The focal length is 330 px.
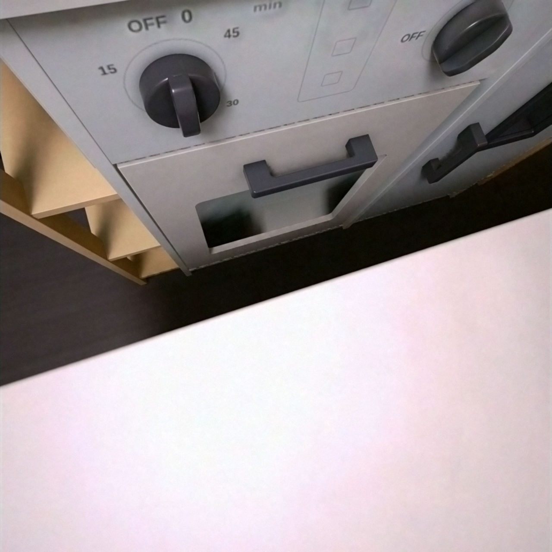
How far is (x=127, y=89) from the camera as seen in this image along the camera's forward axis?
16.8 cm

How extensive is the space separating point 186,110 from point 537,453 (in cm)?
29.5

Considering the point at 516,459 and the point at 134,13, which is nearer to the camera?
the point at 134,13

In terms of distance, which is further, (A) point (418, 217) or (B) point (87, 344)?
(A) point (418, 217)

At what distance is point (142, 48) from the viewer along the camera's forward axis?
149mm

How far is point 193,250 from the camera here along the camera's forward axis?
47.8 cm

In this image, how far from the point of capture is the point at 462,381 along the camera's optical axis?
0.218 meters

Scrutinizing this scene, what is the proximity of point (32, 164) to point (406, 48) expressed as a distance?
29.8cm

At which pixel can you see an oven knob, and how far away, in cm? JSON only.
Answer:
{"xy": [478, 39], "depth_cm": 19.6}

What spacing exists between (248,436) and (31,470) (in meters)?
0.118

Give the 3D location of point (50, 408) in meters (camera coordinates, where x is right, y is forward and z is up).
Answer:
(-0.126, 0.186, -0.074)

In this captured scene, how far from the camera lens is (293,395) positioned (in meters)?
0.203

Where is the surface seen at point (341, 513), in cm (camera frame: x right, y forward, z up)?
(3.9, 19.5, -14.0)

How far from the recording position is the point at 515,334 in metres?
0.228

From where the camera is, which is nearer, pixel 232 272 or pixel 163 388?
pixel 163 388

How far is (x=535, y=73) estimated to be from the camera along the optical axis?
29.0 cm

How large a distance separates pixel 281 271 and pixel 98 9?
21.70 inches

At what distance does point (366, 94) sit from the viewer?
9.48 inches
